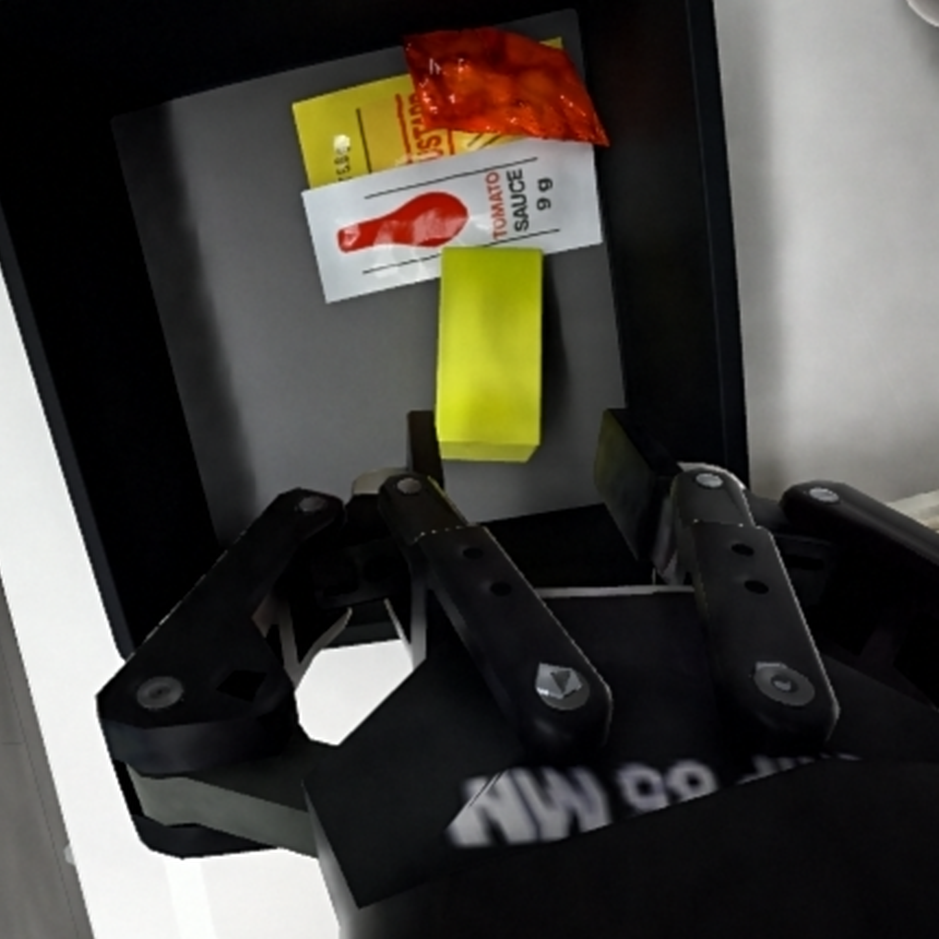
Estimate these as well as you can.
| jaws-to-yellow packet at pixel (365, 123) translation (centimetres; count right and up and forward as positive) | (-3.8, 7.0, 6.6) |
| pre-approach end effector alignment for the sauce packet at pixel (402, 226) (centimetres; use signs: + is right and up) | (-2.8, 4.4) |
| the red wrapper forward offset from the fingertips along the gripper's axis (centimetres) | 6.1 |
